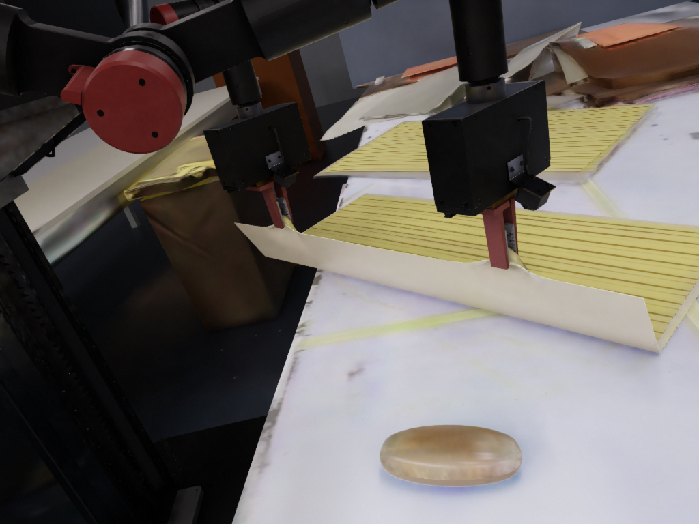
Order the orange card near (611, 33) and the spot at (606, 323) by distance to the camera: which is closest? spot at (606, 323)
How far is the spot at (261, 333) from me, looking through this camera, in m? 2.28
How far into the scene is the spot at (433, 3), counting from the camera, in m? 2.23
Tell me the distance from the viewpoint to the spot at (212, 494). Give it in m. 1.14
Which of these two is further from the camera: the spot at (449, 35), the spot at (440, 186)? spot at (449, 35)
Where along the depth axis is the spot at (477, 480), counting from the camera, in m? 0.44
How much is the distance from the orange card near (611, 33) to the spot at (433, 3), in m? 0.97
